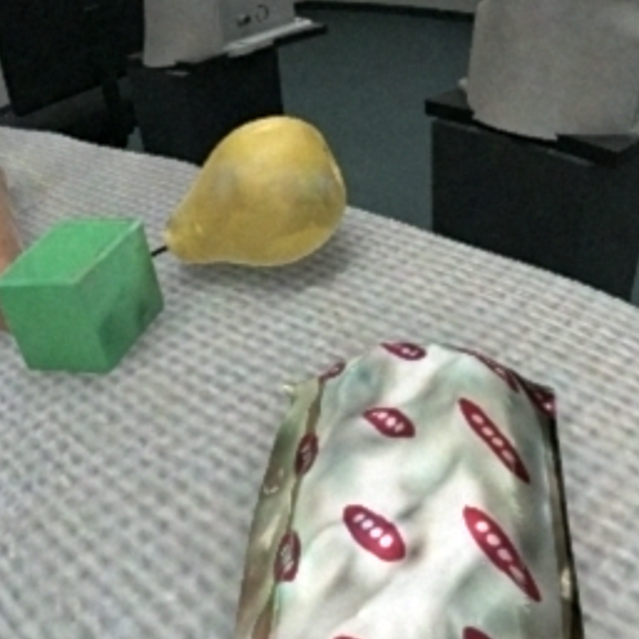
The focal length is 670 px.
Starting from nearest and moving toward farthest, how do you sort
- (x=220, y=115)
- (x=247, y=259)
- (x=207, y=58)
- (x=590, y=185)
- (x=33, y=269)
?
(x=33, y=269) < (x=247, y=259) < (x=590, y=185) < (x=207, y=58) < (x=220, y=115)

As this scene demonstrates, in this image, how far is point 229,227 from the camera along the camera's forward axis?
311 millimetres

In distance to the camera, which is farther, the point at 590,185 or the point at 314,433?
the point at 590,185

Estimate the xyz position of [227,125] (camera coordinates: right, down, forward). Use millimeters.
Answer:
(-120, -244, 821)

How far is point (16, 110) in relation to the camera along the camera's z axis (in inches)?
53.42

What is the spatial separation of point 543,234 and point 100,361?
341 mm

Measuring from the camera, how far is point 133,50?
1.46 meters

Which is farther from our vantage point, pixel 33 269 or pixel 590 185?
pixel 590 185

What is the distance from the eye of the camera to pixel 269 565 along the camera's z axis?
183mm

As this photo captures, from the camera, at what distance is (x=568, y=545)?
172mm

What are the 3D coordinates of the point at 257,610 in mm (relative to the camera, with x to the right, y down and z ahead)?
(-19, 77, 169)

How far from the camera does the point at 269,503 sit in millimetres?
202

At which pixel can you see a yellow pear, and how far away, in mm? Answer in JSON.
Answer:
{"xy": [282, 160], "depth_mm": 301}

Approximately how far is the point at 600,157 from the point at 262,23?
528 millimetres

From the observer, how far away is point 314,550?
0.17 metres

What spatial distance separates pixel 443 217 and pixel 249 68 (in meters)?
0.39

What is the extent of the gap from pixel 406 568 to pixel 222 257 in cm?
21.0

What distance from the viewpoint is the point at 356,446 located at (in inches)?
7.51

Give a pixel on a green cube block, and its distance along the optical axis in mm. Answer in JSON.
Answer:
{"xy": [85, 299], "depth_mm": 275}
